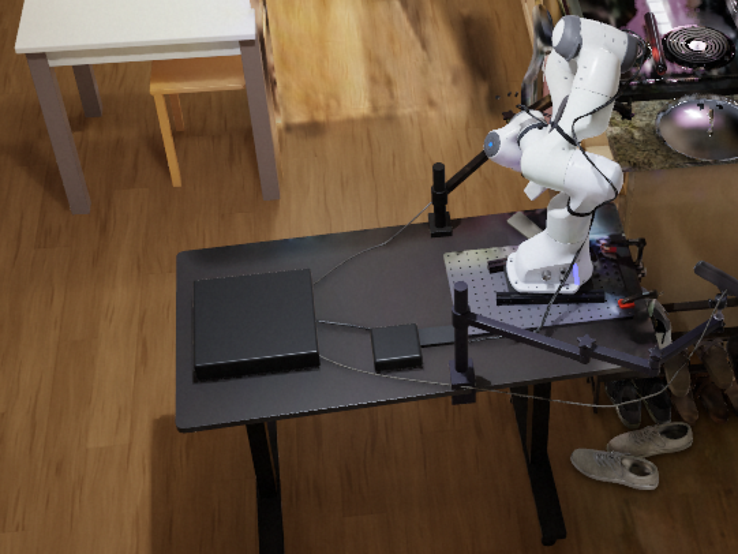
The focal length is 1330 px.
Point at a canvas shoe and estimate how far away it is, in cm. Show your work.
Position in the image: (660, 438)
Edges: (607, 448), (691, 432)
Size in the image = sqrt((691 - 607)^2 + (448 - 432)^2) = 86 px
Physical size: about 26.5 cm
Distance = focal length * physical size / size in the image = 1330 * 26.5 / 86 = 409.8 cm
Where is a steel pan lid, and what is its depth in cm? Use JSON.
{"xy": [727, 130], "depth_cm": 384.5}
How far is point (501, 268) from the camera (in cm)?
351.5
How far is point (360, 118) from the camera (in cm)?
526.2
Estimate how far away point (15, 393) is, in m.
4.236
